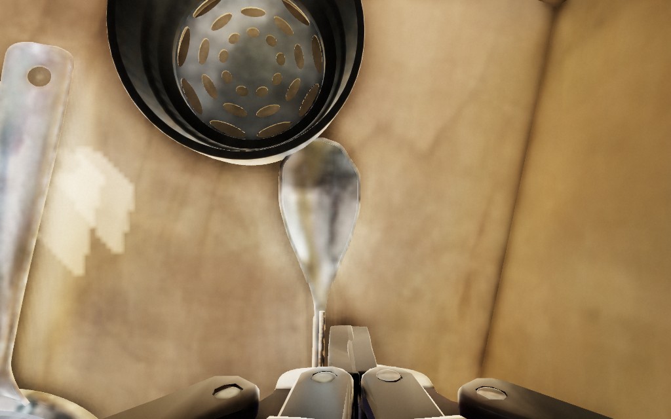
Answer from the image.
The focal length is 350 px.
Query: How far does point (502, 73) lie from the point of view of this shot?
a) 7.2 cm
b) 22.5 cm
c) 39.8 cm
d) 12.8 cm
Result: d
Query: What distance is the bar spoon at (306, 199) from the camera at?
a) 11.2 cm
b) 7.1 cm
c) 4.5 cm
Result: a
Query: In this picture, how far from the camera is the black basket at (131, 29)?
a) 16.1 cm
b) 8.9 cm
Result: b
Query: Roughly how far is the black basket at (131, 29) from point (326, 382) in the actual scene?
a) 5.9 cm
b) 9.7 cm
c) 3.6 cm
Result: b
